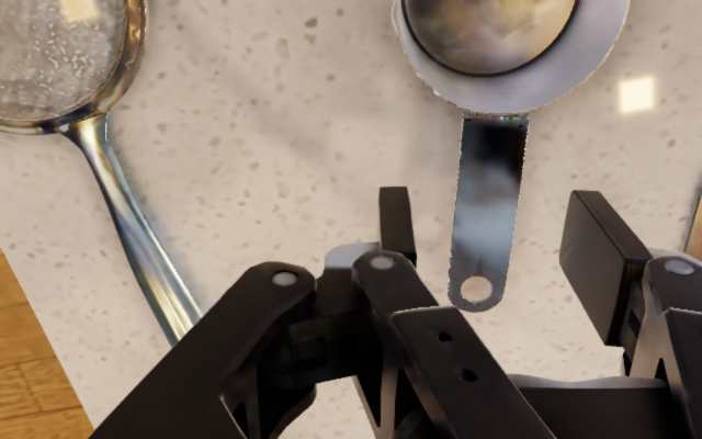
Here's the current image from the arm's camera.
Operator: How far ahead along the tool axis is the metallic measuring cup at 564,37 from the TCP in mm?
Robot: 36
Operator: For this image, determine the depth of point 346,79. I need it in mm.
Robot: 195
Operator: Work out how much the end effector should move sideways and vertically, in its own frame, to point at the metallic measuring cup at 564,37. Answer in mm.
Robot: right: 25; up: 40
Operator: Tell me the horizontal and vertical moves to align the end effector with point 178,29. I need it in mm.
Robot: left: 83; up: 42
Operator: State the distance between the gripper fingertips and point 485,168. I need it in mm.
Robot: 16
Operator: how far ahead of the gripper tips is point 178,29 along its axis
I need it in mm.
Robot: 37
